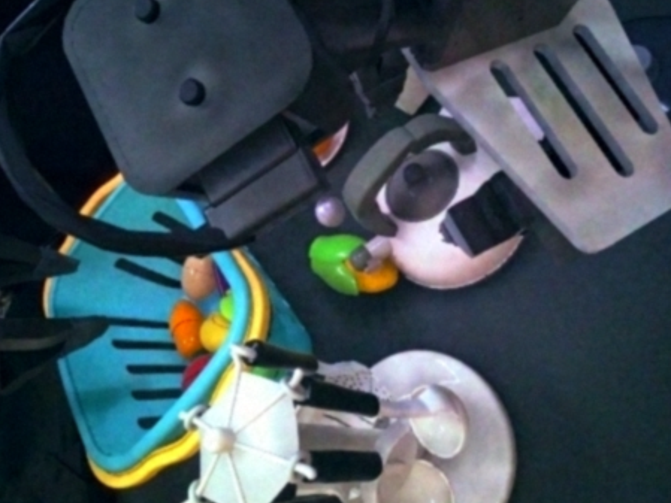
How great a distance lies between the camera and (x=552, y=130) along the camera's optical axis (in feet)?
0.428

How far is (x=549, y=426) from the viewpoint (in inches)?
12.91

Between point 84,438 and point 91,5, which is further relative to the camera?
point 84,438

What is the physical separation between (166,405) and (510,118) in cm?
41.0

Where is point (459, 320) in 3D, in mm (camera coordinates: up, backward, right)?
(-54, -387, 98)

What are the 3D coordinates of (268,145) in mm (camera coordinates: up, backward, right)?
(20, -96, -13)

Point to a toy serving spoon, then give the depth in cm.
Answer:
(437, 435), 34.2 cm

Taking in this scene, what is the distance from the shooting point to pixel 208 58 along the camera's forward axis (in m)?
0.096

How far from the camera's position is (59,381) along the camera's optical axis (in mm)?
627

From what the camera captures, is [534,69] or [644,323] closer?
[534,69]

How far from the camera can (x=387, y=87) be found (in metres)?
0.237

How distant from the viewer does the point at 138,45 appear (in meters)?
0.102

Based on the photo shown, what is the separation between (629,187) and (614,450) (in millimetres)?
244

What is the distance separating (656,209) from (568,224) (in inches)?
1.04

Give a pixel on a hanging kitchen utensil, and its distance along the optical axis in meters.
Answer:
(380, 470), 0.249 meters

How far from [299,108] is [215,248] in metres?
0.032

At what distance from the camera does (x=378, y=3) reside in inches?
4.23

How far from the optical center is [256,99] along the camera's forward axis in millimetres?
92

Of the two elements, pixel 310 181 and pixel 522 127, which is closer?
pixel 310 181
